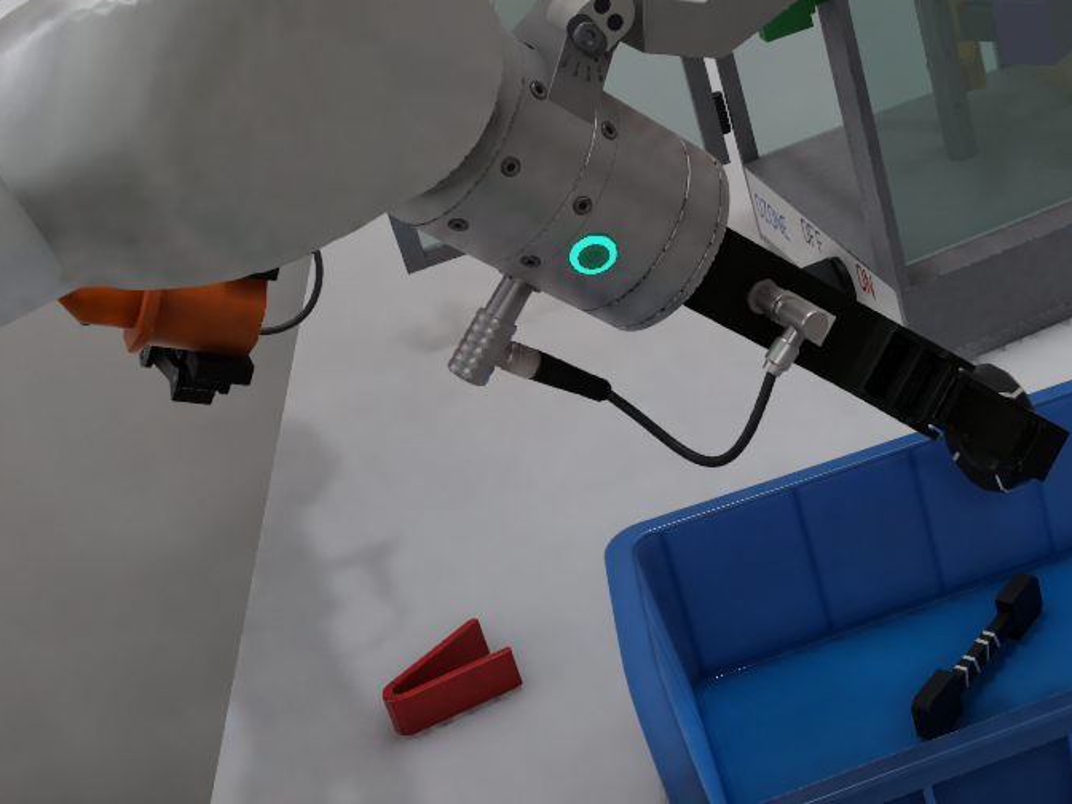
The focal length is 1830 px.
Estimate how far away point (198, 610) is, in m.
1.609
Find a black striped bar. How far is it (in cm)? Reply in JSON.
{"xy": [1012, 602], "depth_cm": 68.2}
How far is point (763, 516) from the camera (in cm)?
69.3
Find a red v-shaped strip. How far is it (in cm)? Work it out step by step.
Pixel: (420, 693)
Endpoints: (384, 703), (510, 646)
Span in the image = √((510 - 384)² + (703 - 646)²) = 138 px
True span ≈ 5.2 cm
Depth = focal length × true span / span in the image = 1830 × 5.2 / 138 = 69.0 cm
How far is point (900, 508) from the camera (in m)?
0.706
